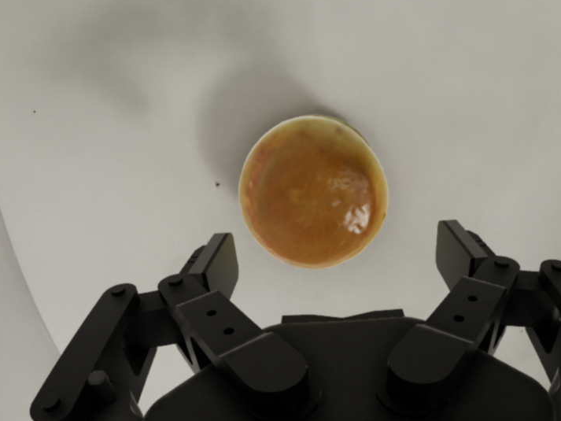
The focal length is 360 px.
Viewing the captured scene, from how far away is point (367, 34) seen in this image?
205 mm

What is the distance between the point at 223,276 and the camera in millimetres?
132

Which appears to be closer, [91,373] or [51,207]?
[91,373]

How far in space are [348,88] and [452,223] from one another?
123 mm

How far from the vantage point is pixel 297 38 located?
0.691ft

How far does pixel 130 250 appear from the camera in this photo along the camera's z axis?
27.5 centimetres

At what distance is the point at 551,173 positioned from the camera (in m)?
0.217

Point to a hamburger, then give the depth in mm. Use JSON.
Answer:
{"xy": [306, 219], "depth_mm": 182}

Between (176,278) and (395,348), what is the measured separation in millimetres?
71

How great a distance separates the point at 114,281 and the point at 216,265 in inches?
8.11

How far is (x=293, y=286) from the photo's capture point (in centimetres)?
26.9

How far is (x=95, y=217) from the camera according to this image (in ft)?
0.882

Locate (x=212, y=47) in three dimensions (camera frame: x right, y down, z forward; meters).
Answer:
(-0.046, -0.106, 0.218)

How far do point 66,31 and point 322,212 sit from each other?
0.235 meters

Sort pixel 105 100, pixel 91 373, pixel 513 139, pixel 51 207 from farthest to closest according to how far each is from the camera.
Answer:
pixel 51 207, pixel 105 100, pixel 513 139, pixel 91 373

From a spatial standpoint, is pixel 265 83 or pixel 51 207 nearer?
pixel 265 83

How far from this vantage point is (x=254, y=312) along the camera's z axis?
281mm

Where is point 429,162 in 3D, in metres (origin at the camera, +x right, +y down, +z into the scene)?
(0.099, -0.033, 0.228)
